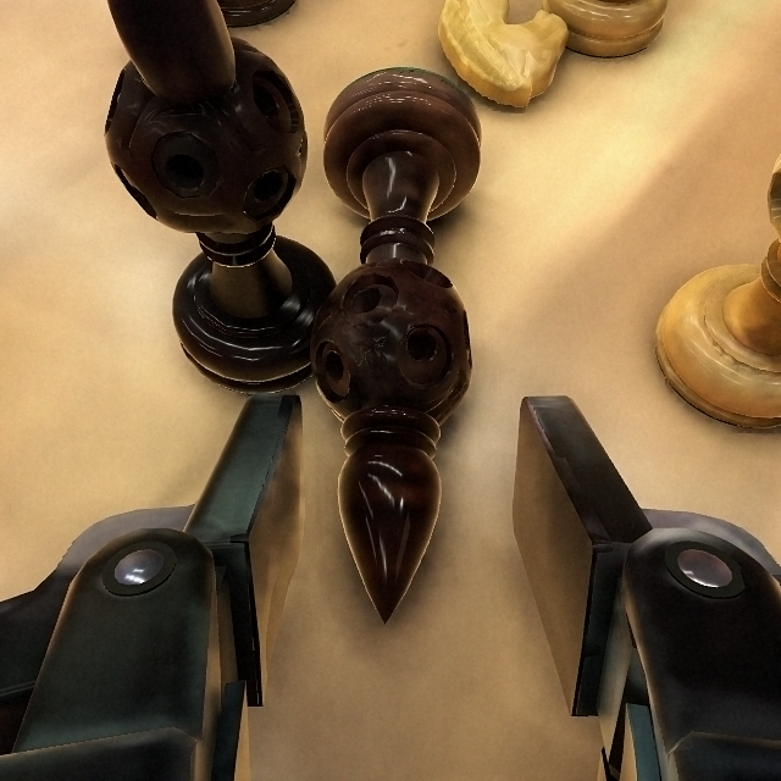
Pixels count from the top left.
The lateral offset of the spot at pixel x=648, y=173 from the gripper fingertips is 52 millimetres right.
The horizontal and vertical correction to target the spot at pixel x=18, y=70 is 90 millimetres left and 51 millimetres up.
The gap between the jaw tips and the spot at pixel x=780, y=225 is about 59 millimetres.
